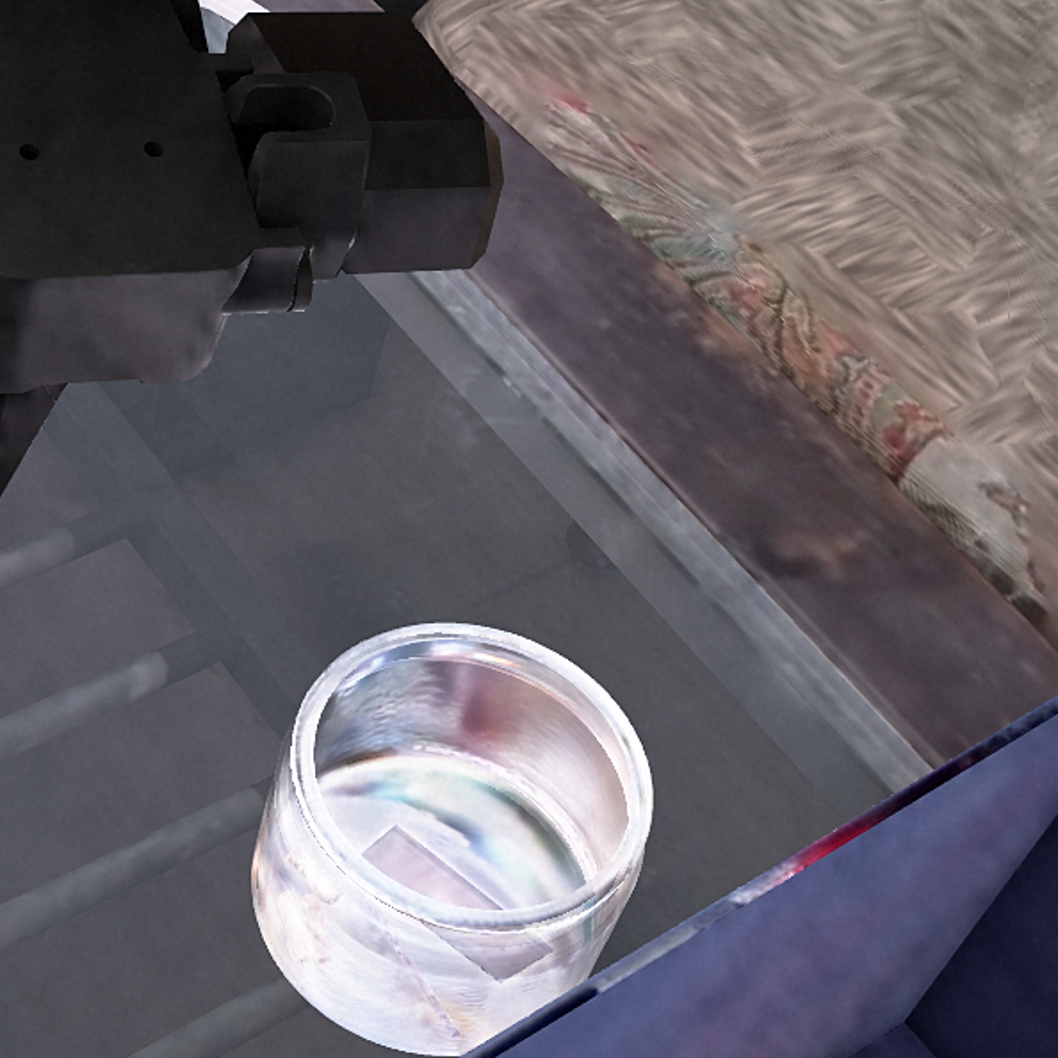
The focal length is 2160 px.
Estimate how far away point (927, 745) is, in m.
0.501
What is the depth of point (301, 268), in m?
0.343
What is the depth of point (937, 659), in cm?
51.7
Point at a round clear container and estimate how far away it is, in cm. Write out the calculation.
Pixel: (458, 895)
Opposite edges: (350, 1030), (542, 646)
Apparent span = √((542 - 350)² + (1030 - 646)²) = 429 px
Actual span ≈ 8.6 cm
Depth = focal length · actual span / apparent span = 2160 · 8.6 / 429 = 43.3 cm
